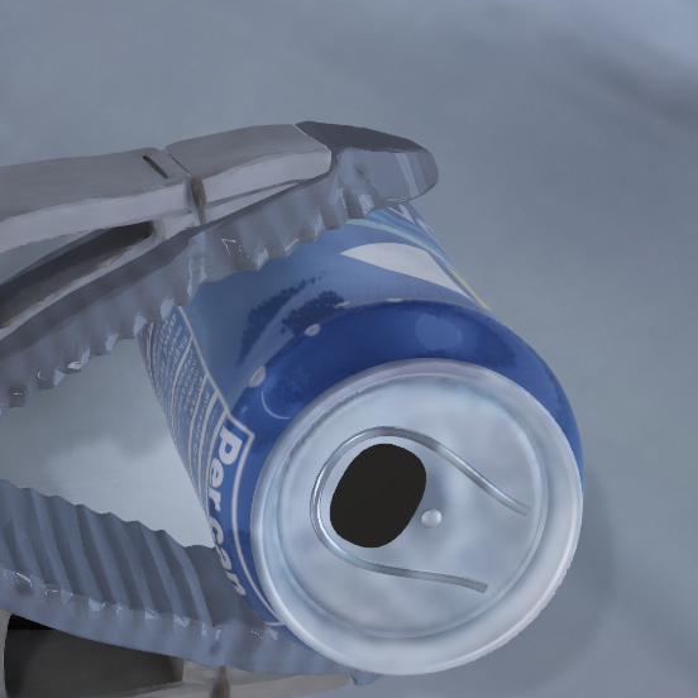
[request] Estimate the real-world distance between pixel (551, 407) and pixel (439, 295).
[reply] 26 millimeters
[request] How much more distant from the viewpoint is pixel (464, 34) than pixel (5, 290)?
[reply] 130 millimeters
[request] Find the real distance, not the image one, between pixel (563, 450) and pixel (474, 234).
[reply] 169 millimeters
[request] Let me know the depth of pixel (439, 295).
[reply] 381 millimeters
